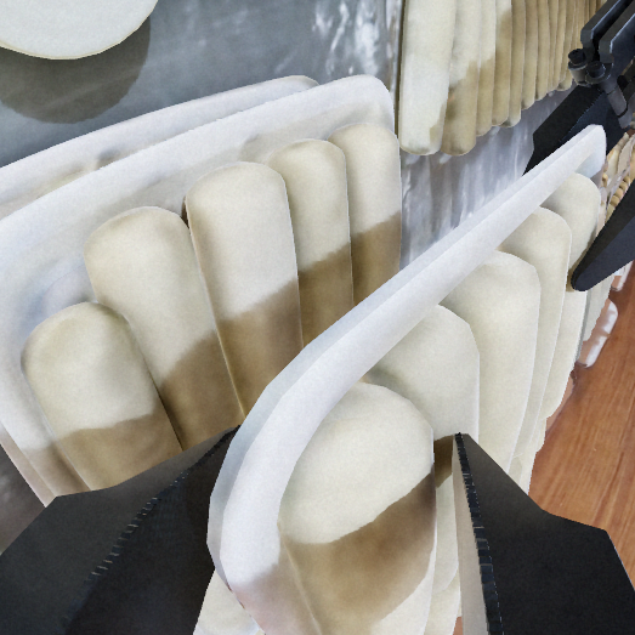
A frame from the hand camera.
What's the range from the camera to the point at [20, 509]?
[A] 3.8 cm [B] 2.0 cm [C] 7.4 cm [D] 14.4 cm
=> [D]
The point at [509, 276] and the point at [20, 509]: distance?
[A] 27.0 cm [B] 43.6 cm [C] 70.6 cm [D] 16.7 cm
=> [D]
Depth check: is the point at [262, 122] in front of the point at [75, 359] from the camera's point of view?
[A] Yes [B] No
=> [B]
depth from camera for the point at [509, 276]
[A] 3.9 cm [B] 8.5 cm
=> [B]
please estimate depth for the point at [366, 587]
[A] 16.7 cm [B] 10.2 cm [C] 6.3 cm
=> [C]
